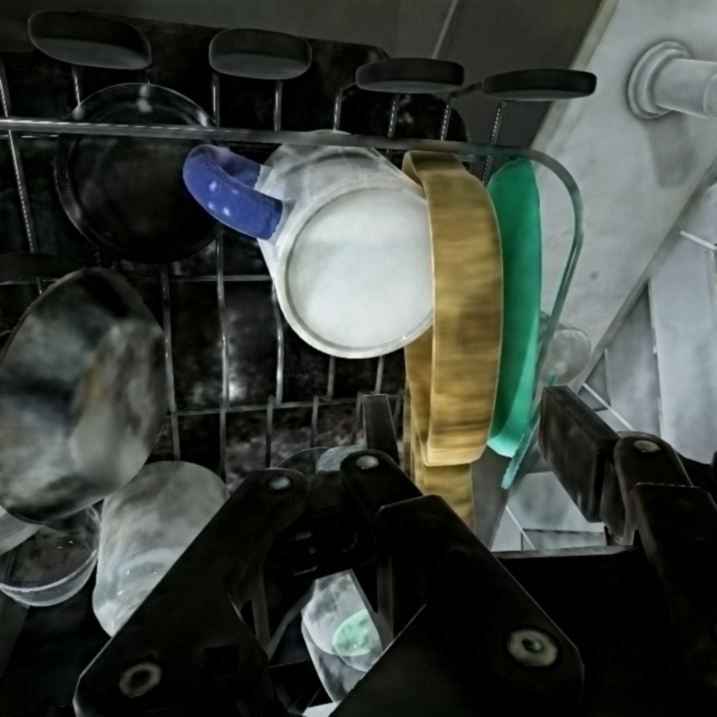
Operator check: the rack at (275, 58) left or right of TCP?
Left
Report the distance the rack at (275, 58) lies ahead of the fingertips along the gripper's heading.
0.074m
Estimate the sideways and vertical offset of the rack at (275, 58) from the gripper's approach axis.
Left: 0.059m, up: 0.107m
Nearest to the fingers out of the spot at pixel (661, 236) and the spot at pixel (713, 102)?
The spot at pixel (713, 102)
